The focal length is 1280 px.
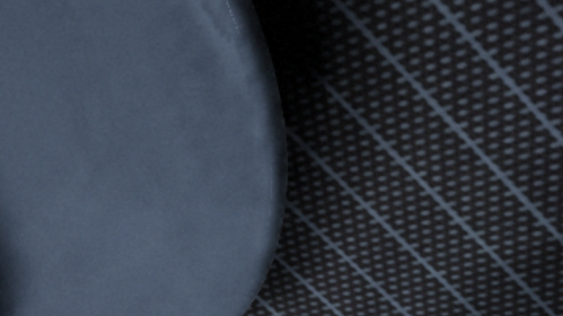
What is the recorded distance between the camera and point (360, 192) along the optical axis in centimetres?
20.8

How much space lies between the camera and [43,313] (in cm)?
25.2

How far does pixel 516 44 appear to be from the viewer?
6.88 inches

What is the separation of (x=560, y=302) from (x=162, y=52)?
3.08 inches

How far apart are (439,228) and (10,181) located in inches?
3.07

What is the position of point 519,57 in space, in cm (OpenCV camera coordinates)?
(3.3, -1.4, 17.6)

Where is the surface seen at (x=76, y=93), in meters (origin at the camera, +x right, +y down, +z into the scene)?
(-0.033, -0.010, 0.206)

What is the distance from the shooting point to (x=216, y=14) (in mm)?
168

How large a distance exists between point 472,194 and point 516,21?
36mm

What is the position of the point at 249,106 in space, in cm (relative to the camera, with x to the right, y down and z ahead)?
(-0.4, -0.7, 17.7)

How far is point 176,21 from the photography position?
179 mm

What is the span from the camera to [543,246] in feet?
0.66

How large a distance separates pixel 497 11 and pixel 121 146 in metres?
0.07

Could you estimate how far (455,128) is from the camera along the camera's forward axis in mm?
190

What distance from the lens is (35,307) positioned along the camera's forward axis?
0.828 feet

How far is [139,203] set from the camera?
0.22 metres
